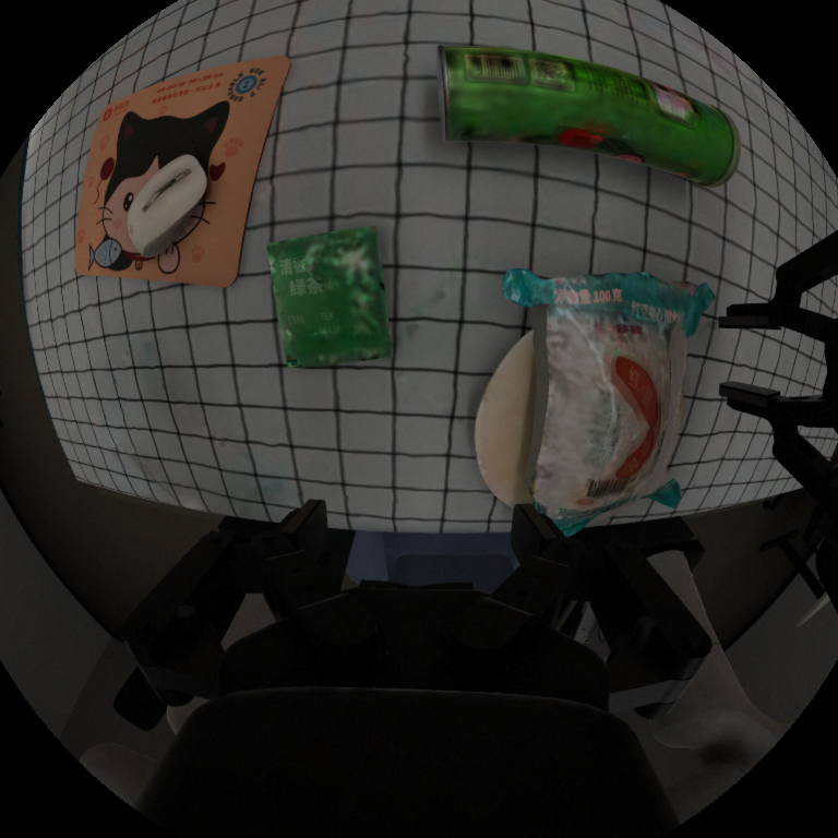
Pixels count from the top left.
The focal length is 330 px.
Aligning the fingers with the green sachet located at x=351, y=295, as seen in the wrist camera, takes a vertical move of 123 mm up.
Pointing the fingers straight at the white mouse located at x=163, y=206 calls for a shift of 198 mm left and 206 mm up.
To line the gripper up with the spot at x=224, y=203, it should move 154 mm left and 207 mm up.
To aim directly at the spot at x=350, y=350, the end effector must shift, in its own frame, up.
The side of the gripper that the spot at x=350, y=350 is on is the left.
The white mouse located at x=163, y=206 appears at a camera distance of 165 mm.
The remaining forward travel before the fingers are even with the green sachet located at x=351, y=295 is 89 mm.
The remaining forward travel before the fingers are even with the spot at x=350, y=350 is 103 mm.
